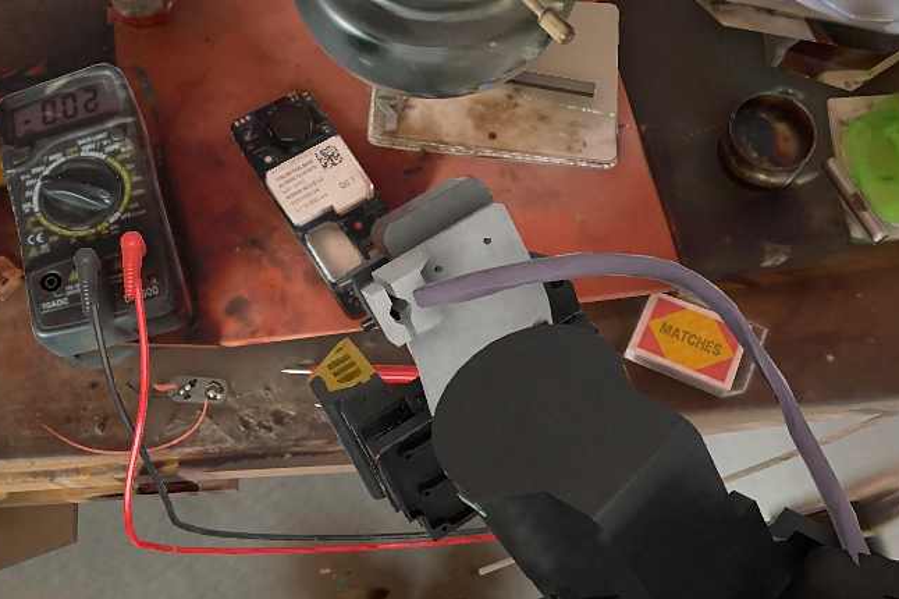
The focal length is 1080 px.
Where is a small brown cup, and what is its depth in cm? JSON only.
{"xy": [774, 131], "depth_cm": 53.0}
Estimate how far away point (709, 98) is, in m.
0.554
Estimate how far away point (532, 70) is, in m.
0.546
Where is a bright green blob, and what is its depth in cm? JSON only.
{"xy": [898, 183], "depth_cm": 52.6}
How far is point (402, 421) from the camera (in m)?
0.402
